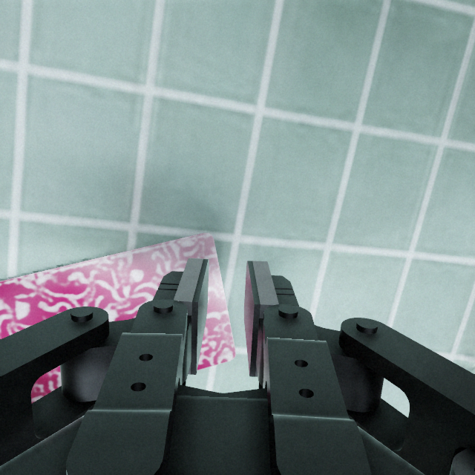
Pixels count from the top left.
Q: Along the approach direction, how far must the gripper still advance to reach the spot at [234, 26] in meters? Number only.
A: 0.027
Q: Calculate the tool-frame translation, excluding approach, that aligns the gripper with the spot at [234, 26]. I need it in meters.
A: 0.003 to the right / 0.085 up
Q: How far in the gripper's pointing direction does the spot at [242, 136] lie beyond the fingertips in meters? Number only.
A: 0.028
